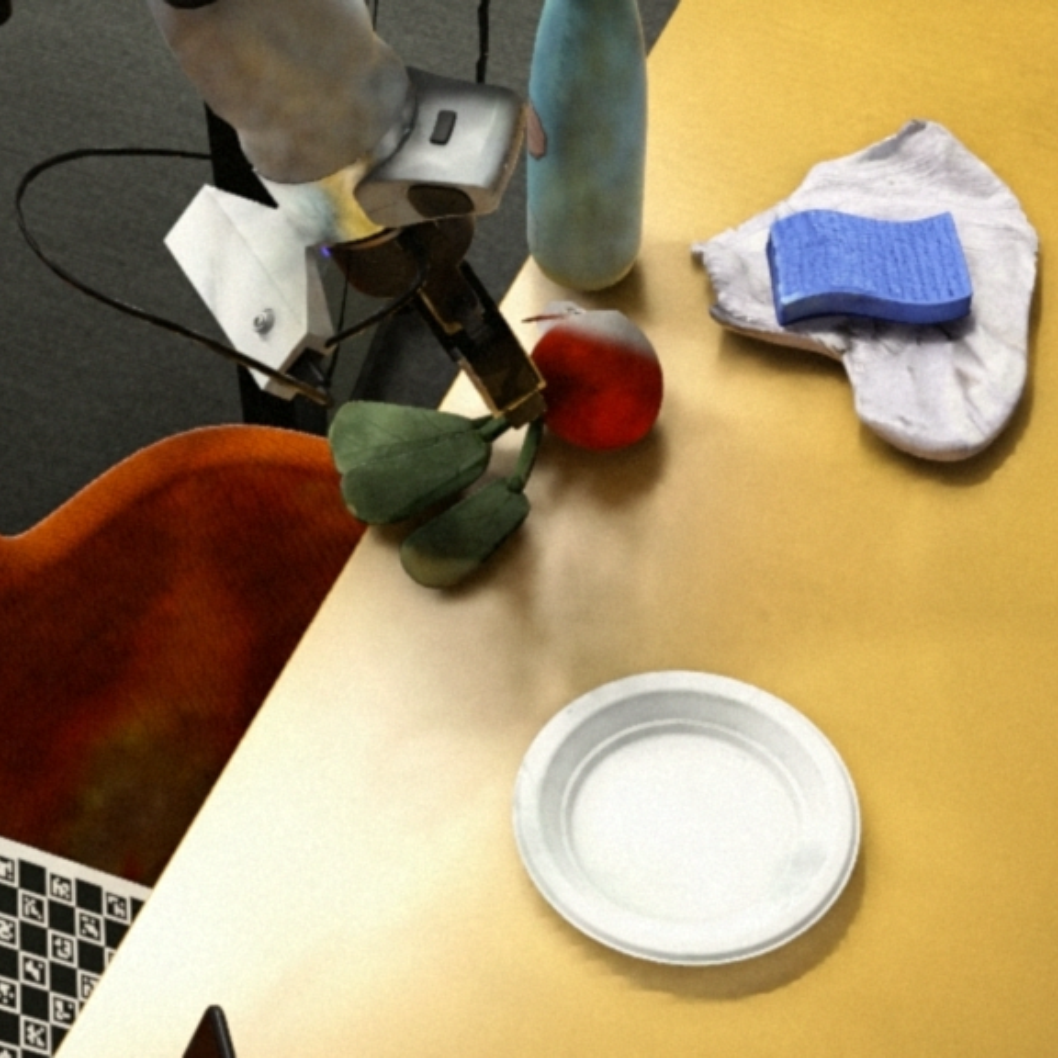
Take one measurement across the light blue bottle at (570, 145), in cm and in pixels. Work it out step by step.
Physical size: about 6.7 cm
Endpoints: (527, 145), (646, 145)
Size in the image = 646 - 527 = 119 px
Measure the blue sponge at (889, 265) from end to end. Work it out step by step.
Physical size: about 11.2 cm
Endpoints: (769, 268), (965, 264)
Size in the image = sqrt((965 - 769)^2 + (268 - 264)^2) = 196 px
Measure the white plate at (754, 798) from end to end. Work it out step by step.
Physical size: about 17.1 cm
Endpoints: (512, 818), (859, 818)
Size in the image = 859 - 512 = 347 px
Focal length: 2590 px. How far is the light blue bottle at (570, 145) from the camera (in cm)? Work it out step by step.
Depth = focal length * physical size / size in the image = 2590 * 6.7 / 119 = 145.8 cm
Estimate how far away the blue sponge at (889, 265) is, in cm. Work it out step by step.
Depth = focal length * physical size / size in the image = 2590 * 11.2 / 196 = 148.0 cm
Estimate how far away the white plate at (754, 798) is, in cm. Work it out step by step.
Depth = focal length * physical size / size in the image = 2590 * 17.1 / 347 = 127.6 cm
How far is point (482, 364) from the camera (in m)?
1.304
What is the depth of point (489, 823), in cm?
129.9
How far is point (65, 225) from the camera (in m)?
2.631
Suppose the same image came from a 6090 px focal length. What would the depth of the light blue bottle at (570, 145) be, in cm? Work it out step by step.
Depth = focal length * physical size / size in the image = 6090 * 6.7 / 119 = 342.9 cm
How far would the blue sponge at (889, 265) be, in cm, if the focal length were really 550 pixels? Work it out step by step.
Depth = focal length * physical size / size in the image = 550 * 11.2 / 196 = 31.4 cm
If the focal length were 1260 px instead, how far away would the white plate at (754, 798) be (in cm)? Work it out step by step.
Depth = focal length * physical size / size in the image = 1260 * 17.1 / 347 = 62.1 cm
